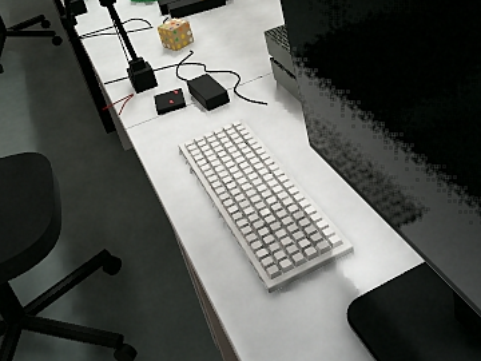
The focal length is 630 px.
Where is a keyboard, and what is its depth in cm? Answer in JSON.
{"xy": [281, 229], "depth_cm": 91.5}
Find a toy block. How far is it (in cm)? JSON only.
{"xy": [171, 39], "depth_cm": 154.1}
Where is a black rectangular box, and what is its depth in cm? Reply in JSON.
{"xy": [197, 88], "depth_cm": 130.5}
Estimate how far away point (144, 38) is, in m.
1.666
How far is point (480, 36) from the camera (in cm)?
42.5
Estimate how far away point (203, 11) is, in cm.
175.7
